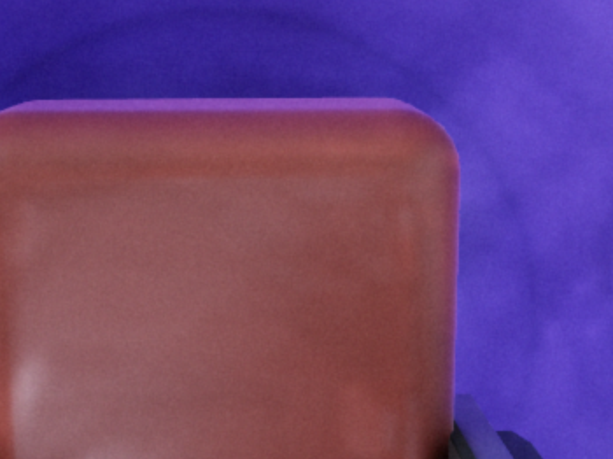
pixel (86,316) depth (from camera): 0.14 m.
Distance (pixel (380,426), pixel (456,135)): 0.06 m.
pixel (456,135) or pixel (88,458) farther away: Pixel (456,135).
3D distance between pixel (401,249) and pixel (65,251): 0.04 m.
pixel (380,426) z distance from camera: 0.15 m.
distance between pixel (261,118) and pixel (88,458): 0.05 m.
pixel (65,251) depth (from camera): 0.14 m.
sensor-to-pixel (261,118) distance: 0.14 m.
